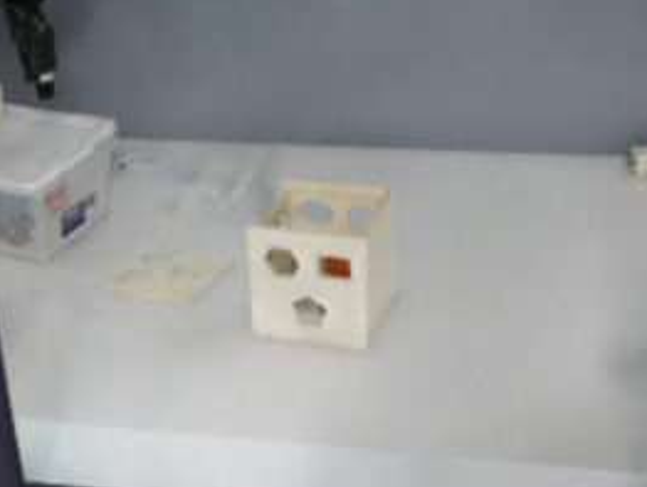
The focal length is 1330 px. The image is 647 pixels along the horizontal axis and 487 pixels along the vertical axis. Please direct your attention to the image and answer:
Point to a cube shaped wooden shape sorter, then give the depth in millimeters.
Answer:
[277,280], 1527 millimeters

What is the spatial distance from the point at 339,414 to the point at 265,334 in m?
0.184

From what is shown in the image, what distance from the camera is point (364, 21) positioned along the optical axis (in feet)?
6.428

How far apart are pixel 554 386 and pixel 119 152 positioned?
0.885 metres

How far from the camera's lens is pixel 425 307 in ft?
5.307

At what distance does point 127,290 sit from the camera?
1.669m

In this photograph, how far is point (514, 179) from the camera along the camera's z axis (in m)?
1.930

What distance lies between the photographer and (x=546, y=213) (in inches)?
72.05

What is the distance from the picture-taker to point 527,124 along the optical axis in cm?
198.8

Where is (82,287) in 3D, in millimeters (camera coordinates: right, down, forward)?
(-308, 56, 1688)

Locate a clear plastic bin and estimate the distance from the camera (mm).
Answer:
(35, 221), 1714 mm

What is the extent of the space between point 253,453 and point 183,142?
81.0 centimetres

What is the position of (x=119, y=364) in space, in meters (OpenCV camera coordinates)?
(-0.236, 0.140, 1.523)

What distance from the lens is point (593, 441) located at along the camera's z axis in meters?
1.368

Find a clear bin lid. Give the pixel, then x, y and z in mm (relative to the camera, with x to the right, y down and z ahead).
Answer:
(3, 159), at (-429, -113, 1776)

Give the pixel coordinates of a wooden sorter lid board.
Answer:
(164,290)

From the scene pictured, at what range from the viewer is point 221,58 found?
2024 mm

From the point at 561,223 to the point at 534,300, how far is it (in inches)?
8.26
